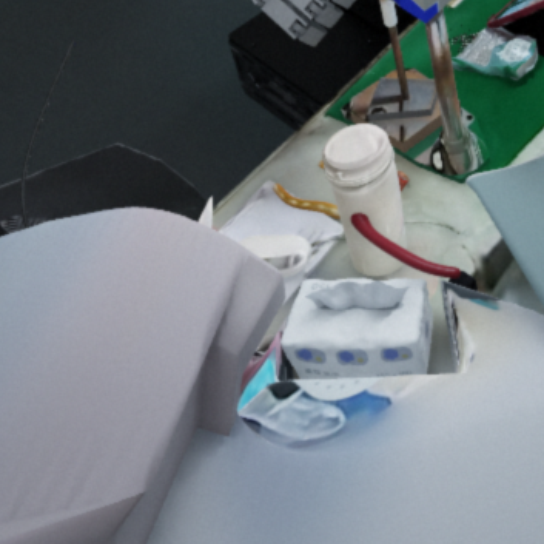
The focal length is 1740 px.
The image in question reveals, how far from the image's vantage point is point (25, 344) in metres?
1.705

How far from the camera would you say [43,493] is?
5.169 feet

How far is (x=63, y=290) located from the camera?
1.744m

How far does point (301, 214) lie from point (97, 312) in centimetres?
50.8

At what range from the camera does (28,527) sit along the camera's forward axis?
5.030 ft

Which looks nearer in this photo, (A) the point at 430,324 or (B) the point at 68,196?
(A) the point at 430,324

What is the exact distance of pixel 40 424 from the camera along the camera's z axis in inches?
64.26

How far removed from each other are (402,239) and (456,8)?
460 mm

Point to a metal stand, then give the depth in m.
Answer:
(409, 113), 2.205 m

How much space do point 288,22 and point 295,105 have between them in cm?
85.9

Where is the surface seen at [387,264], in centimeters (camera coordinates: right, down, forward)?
(13.7, -0.9, 206.6)

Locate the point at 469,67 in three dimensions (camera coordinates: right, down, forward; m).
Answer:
(0.258, -0.268, 2.280)

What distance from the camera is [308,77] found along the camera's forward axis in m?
2.923

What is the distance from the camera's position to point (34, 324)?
1.721 metres

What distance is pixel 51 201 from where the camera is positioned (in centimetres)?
289.0

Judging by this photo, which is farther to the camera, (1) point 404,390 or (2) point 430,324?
(2) point 430,324

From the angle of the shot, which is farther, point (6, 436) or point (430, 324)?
point (430, 324)

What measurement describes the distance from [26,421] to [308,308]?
43.7 cm
